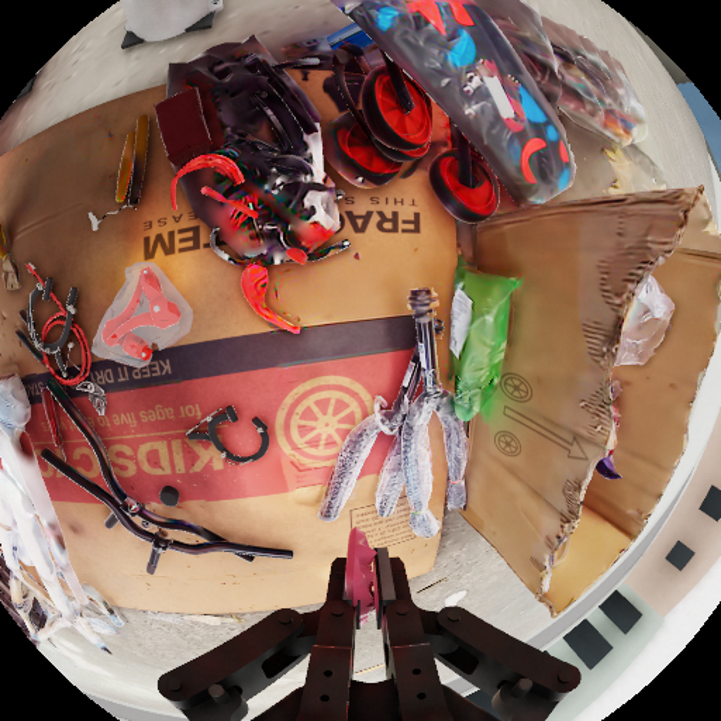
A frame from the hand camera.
[request] Give the fingertip-relative position of the green plastic packet at pixel (479, 369), gripper frame. Report lengths in inches. A rough figure will do.
[reply] 7 inches right; 2 inches up; 12 inches forward
[request] tcp to the wrapped fork at pixel (338, 496) along the approach axis, how far
Report lengths in inches. A rough figure will do.
[reply] approx. 14 inches
[request] Say whether the arm needs to shift left or right to align with the wrapped fork at pixel (338, 496).
[reply] left
